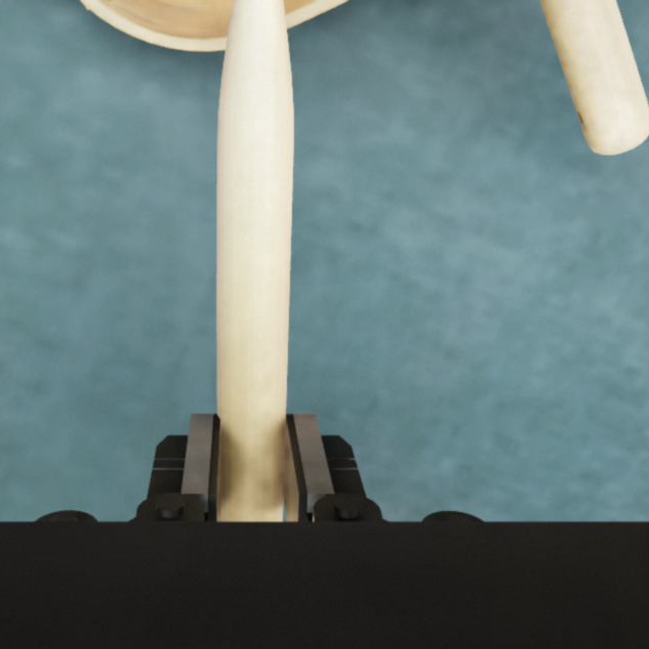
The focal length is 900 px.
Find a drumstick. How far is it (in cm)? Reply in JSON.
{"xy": [260, 347], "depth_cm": 18.6}
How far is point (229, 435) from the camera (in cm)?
19.5
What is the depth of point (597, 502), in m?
0.33
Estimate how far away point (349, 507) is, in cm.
15.8
